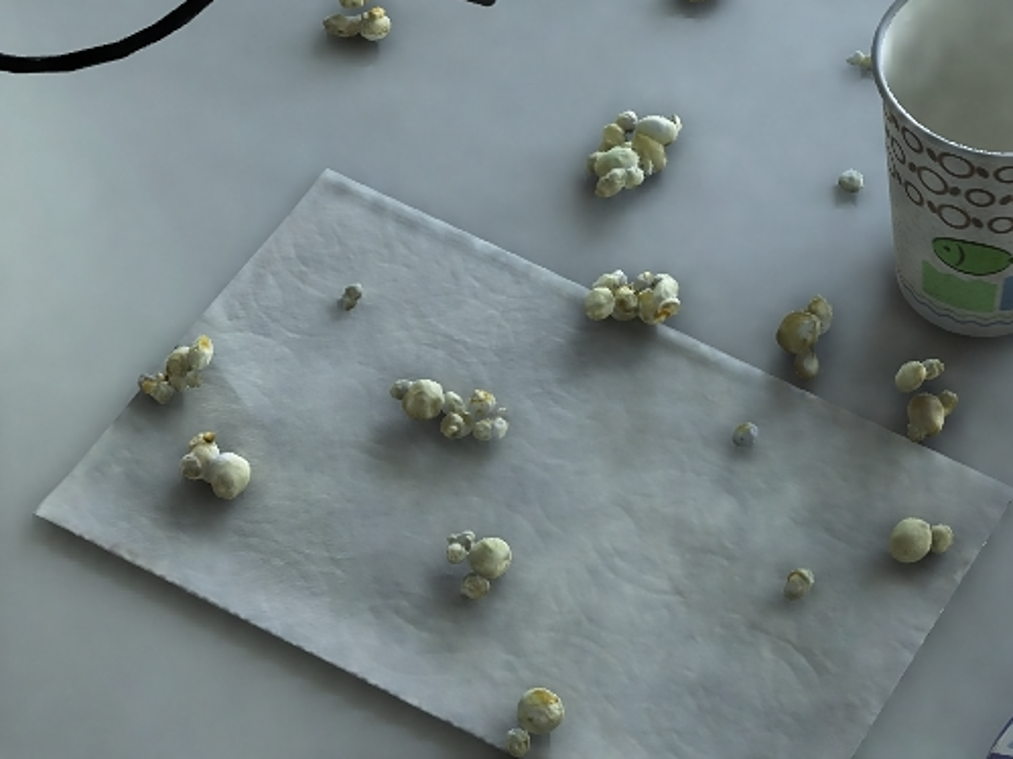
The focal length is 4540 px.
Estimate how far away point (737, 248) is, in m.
1.610
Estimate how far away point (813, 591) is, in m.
1.514
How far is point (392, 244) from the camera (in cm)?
160.2
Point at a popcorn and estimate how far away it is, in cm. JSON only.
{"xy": [658, 293], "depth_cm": 157.5}
